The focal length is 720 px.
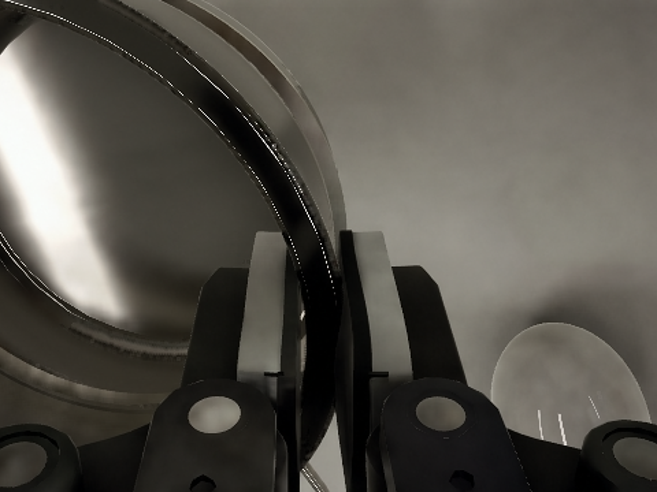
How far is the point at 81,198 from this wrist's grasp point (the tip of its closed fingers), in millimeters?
60

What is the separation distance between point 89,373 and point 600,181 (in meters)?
0.132

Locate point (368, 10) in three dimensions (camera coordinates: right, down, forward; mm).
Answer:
(10, -57, 175)

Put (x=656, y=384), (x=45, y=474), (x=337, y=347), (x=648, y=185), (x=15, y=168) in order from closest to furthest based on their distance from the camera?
(x=45, y=474)
(x=337, y=347)
(x=15, y=168)
(x=648, y=185)
(x=656, y=384)

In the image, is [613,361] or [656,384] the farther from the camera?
[656,384]

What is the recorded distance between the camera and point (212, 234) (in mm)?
145

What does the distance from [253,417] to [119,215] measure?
0.287 feet

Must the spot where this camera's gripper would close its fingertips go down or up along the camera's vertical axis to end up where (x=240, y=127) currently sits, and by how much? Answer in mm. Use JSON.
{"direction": "up", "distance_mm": 19}

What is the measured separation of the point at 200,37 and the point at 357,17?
0.272 ft

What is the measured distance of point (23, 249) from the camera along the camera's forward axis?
15.5cm

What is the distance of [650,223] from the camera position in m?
0.189

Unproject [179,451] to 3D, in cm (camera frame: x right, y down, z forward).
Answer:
(-1.4, 1.9, 6.6)

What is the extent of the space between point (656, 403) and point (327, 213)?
0.150 m

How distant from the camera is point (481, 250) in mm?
202

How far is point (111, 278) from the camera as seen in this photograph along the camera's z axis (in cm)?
15.5

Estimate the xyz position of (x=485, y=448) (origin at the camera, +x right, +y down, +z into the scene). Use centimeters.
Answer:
(1.4, 1.9, 6.7)

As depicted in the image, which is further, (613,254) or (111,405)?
(613,254)

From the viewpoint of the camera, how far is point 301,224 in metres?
0.090

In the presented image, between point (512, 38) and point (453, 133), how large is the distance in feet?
0.089

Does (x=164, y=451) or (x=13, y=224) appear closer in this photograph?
(x=164, y=451)

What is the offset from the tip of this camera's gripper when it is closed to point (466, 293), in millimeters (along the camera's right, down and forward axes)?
(42, 8, 94)

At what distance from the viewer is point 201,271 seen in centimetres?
15.0

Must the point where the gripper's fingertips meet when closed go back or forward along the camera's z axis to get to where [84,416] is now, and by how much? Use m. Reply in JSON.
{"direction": "forward", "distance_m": 0.032}

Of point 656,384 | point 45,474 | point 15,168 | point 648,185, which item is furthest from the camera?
point 656,384

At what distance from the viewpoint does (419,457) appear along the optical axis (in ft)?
0.217

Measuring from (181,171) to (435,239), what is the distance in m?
0.087

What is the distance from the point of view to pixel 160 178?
14.1cm
